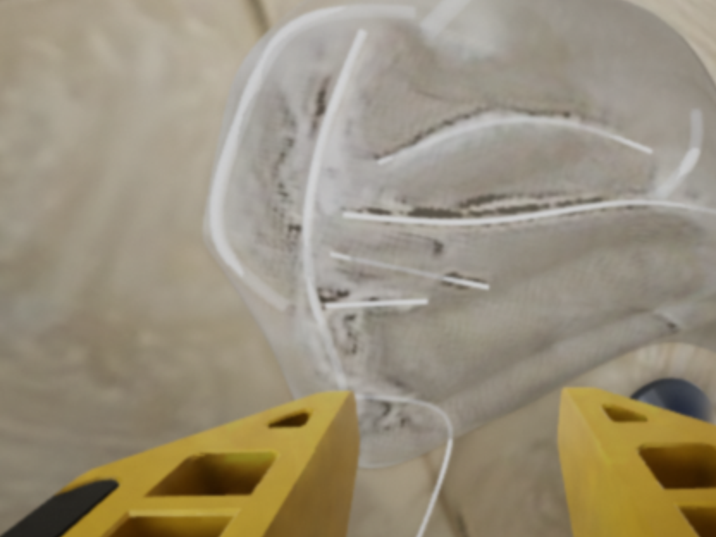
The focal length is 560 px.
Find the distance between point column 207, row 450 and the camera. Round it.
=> 0.08 m.
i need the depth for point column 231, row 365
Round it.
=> 0.17 m.
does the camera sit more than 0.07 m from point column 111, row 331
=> Yes.
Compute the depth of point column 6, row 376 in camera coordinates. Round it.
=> 0.16 m.
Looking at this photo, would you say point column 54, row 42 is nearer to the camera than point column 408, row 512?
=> Yes.
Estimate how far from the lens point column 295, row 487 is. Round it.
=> 0.07 m.
